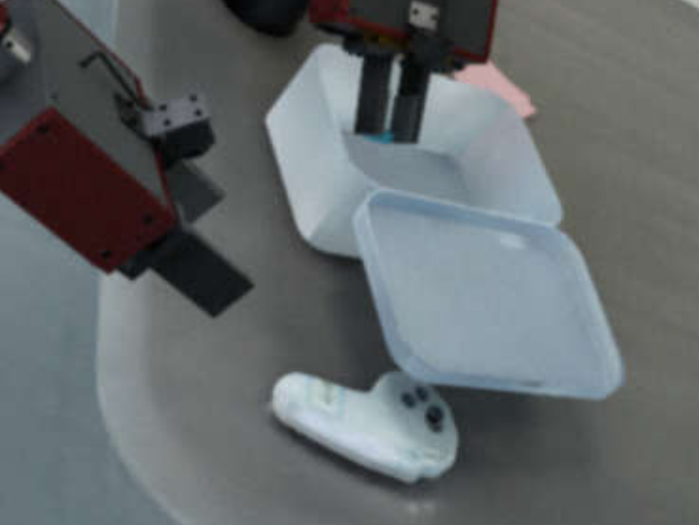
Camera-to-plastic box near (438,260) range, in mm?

972 mm

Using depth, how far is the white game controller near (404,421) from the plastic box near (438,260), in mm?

138 mm

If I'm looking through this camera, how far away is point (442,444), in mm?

897 mm

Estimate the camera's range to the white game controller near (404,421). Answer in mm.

892 mm

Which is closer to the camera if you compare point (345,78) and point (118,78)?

point (118,78)

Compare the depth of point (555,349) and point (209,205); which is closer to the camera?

point (209,205)

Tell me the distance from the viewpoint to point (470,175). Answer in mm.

1172 mm

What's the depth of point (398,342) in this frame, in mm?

876 mm

